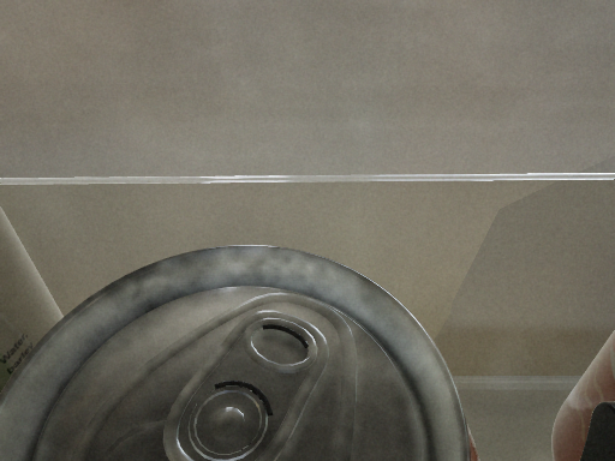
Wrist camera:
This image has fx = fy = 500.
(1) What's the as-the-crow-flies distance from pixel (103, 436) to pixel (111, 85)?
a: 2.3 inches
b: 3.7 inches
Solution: b
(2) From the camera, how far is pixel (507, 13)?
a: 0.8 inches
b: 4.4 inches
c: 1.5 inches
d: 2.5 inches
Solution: b
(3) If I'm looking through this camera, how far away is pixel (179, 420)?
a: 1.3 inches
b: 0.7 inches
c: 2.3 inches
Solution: c
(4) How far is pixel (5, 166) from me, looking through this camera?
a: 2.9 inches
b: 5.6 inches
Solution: b
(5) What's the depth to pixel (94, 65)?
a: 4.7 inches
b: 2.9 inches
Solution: a
